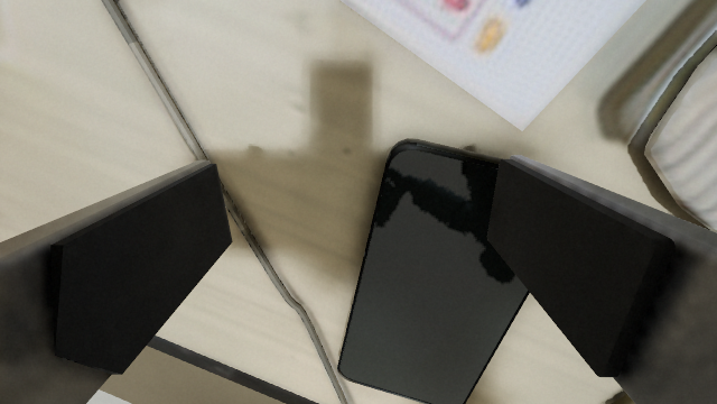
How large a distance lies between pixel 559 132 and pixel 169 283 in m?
0.144

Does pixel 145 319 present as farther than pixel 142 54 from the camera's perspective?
No

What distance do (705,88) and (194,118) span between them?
0.200 m

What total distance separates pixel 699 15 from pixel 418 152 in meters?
0.100

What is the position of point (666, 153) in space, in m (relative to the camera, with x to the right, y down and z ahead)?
(0.109, -0.017, 0.103)

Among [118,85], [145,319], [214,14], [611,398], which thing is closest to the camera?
[145,319]

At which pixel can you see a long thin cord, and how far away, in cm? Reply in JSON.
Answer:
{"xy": [126, 33], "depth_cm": 12.6}

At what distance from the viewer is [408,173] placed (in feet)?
0.417

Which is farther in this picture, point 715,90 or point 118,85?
point 118,85

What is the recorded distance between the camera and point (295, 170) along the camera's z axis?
0.146 metres

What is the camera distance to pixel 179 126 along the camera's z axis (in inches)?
5.56

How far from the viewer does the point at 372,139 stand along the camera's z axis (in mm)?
133

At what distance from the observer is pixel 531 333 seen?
0.543 ft

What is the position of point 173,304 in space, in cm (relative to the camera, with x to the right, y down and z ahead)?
(-4.4, 2.5, 7.0)

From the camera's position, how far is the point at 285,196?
154 mm

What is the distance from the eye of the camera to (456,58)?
112 millimetres

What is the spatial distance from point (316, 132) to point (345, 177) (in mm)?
25

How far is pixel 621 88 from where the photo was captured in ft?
0.354
